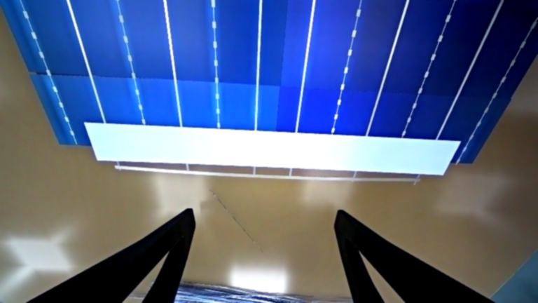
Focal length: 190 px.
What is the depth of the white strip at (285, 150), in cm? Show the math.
Physical span ≈ 18.6 cm
Edge pixels: (90, 141), (451, 158)
Apparent span = √((451 − 90)² + (158 − 141)²) = 361 px
Distance from the camera = focal length × physical span / apparent span = 190 × 18.6 / 361 = 9.8 cm
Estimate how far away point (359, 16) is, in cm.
7.4
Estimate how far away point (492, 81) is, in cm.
8.5
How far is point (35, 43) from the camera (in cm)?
7.6
